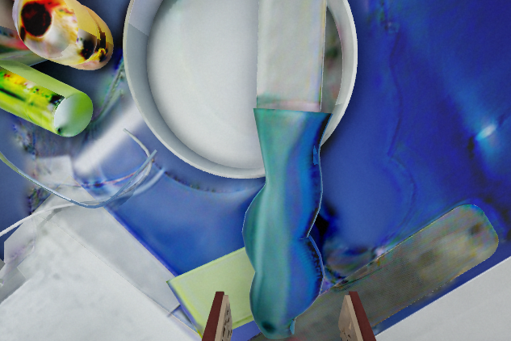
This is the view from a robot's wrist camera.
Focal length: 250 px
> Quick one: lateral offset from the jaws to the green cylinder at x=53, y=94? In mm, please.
103 mm to the left
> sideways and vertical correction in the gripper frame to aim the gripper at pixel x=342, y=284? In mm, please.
37 mm to the right and 23 mm down
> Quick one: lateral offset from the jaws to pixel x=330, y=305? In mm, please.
30 mm to the right
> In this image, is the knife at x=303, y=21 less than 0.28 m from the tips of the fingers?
Yes
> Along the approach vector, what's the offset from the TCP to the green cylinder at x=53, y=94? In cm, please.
About 4.6 cm
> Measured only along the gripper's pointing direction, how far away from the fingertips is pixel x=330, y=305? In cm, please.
About 2.7 cm
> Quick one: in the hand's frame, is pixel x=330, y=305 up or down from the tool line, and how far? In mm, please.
38 mm down
